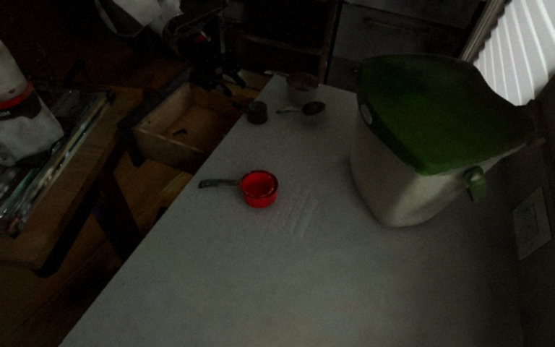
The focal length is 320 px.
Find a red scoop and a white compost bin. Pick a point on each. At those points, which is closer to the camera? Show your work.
Red scoop: at (259, 189), depth ≈ 64.3 cm
White compost bin: at (432, 102), depth ≈ 50.0 cm
Depths: 50.0 < 64.3
Answer: white compost bin
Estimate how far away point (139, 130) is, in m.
0.842
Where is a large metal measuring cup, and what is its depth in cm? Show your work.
Pixel: (298, 82)
Edges: (290, 101), (292, 73)
Size in the image = √((292 − 290)² + (101 − 73)²) = 28 px
True size ≈ 7.8 cm
Depth = focal length × true size ÷ size in the image = 320 × 7.8 ÷ 28 = 89.1 cm
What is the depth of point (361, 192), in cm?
64.0
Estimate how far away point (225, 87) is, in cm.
77.3
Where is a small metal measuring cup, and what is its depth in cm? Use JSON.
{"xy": [311, 108], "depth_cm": 80.3}
